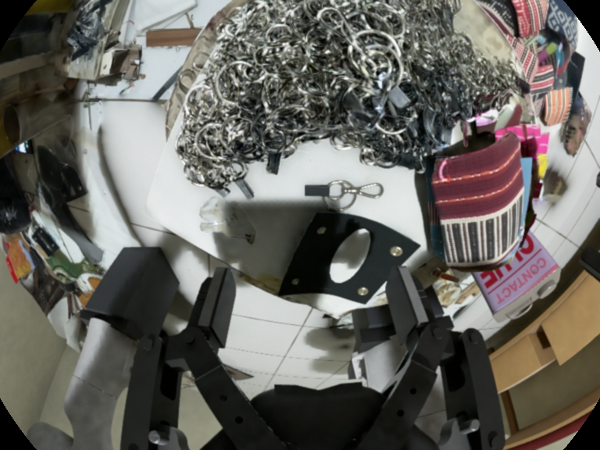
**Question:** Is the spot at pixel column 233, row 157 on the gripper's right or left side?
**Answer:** Left

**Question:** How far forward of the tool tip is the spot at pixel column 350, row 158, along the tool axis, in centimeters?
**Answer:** 9.2 cm

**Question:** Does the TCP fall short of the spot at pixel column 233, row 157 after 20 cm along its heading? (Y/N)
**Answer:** N

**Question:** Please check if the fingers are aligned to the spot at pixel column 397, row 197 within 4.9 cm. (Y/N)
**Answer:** N

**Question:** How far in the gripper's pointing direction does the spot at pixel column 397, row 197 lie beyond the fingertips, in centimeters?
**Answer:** 9.1 cm

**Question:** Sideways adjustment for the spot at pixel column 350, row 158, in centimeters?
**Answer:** Right 3.4 cm

